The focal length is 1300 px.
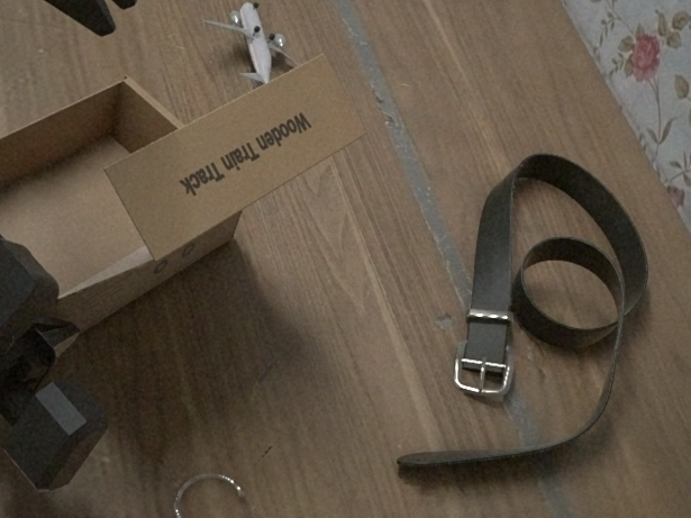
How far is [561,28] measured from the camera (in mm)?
1371

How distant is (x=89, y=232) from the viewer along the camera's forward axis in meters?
0.993

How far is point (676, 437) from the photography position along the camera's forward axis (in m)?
1.038

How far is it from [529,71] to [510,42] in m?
0.044

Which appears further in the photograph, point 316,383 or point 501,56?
point 501,56

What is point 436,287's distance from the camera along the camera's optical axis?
1.067 m

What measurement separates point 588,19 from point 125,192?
76.7 cm

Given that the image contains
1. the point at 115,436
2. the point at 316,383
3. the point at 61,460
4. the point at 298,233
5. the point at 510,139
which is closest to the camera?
the point at 61,460

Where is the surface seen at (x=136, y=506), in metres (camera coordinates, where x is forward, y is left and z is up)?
(0.857, 0.136, -0.161)

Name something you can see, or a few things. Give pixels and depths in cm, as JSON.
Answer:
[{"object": "black belt", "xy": [496, 305], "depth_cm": 105.7}, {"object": "cardboard box", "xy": [119, 208], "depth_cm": 101.8}, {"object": "small grey toy", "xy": [257, 46], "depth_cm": 115.1}]

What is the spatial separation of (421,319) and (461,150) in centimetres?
21.7

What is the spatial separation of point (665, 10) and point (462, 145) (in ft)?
0.824

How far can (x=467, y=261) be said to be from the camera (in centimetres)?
109.8

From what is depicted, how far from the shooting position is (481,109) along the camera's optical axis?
1239 mm

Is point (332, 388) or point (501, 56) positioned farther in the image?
point (501, 56)

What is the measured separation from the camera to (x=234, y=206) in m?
0.799

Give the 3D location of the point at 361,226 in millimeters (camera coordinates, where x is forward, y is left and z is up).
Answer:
(1087, -13, 27)

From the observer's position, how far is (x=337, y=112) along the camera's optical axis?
87.1 centimetres
